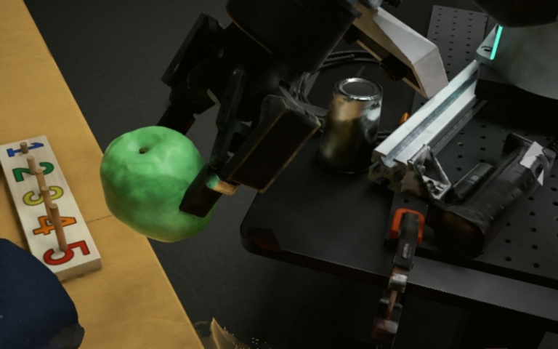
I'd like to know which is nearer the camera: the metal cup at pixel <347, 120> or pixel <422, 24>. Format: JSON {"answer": "metal cup at pixel <347, 120>"}
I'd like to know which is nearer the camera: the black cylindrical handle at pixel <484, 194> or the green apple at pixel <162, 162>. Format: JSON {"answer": "green apple"}
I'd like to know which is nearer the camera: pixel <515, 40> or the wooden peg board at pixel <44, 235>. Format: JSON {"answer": "wooden peg board at pixel <44, 235>"}
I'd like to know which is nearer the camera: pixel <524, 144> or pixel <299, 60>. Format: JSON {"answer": "pixel <299, 60>"}
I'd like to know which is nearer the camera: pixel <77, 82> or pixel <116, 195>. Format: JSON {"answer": "pixel <116, 195>"}
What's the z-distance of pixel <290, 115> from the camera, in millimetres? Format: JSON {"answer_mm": 351}
